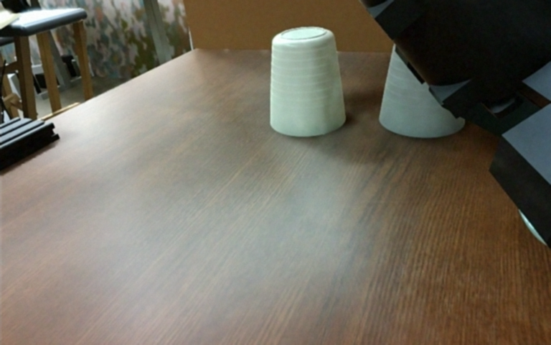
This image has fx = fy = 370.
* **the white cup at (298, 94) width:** 0.065 metres
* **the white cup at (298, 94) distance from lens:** 0.331 metres
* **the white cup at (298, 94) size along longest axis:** 0.100 metres
